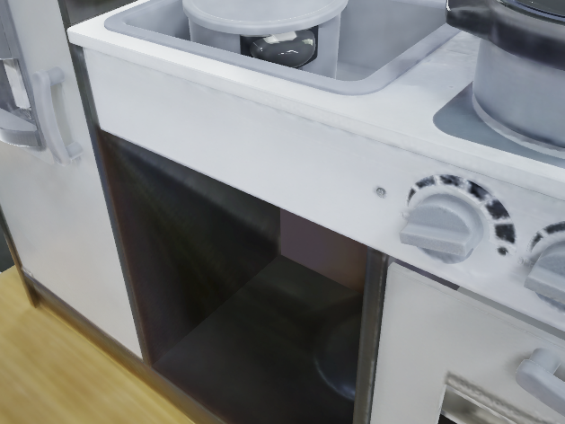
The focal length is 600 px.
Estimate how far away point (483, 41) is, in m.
0.32
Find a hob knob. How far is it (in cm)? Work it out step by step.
Location: (451, 240)
Edges: (412, 211), (478, 245)
Apparent size = √((478 − 412)² + (245 − 211)²) = 74 px
Actual size ≈ 3.9 cm
Depth = focal length × actual size / apparent size = 600 × 3.9 / 74 = 31.6 cm
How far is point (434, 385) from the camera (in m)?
0.43
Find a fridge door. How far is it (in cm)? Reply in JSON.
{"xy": [21, 101], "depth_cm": 65.7}
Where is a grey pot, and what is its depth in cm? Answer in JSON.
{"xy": [522, 102], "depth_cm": 29.4}
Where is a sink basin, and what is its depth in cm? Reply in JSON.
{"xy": [378, 53], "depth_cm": 51.8}
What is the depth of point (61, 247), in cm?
76.4
